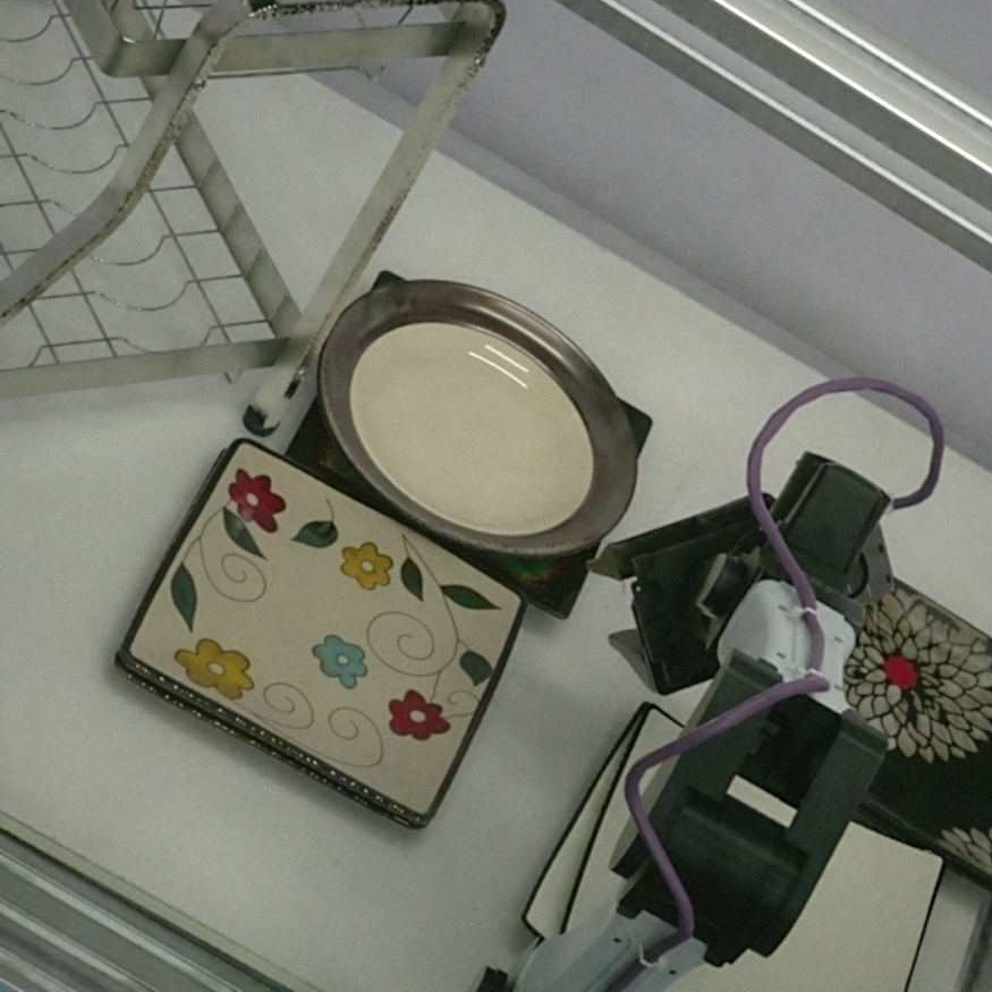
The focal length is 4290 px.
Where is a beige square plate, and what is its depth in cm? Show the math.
Pixel: (390, 667)
Edges: (173, 542), (485, 713)
Size in pixels = √((485 − 173)² + (713 − 542)²) = 356 px
Actual size ≈ 21.6 cm
Depth = focal length × actual size ÷ size in pixels = 4290 × 21.6 ÷ 356 = 260.3 cm
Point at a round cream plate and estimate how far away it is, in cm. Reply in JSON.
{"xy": [397, 374], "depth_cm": 277.9}
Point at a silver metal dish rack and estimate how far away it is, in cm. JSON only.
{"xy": [138, 53], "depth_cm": 235.7}
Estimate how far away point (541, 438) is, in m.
2.801
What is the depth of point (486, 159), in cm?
299.3
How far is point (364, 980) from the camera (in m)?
2.482
